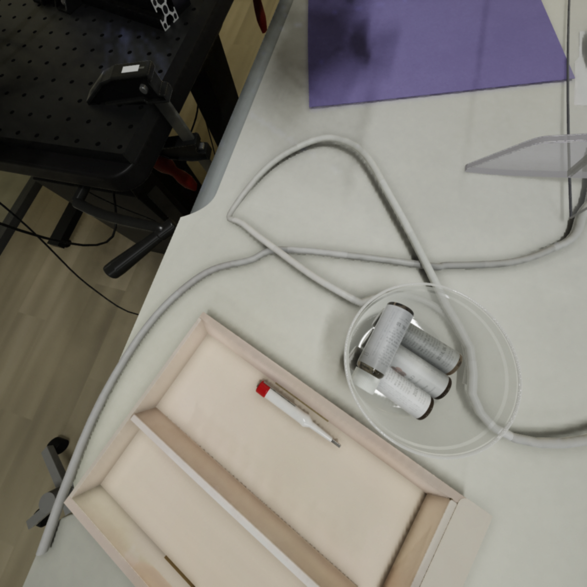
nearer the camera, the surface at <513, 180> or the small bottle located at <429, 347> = small bottle located at <429, 347>
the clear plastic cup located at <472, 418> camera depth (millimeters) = 174
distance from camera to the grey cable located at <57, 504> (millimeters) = 227
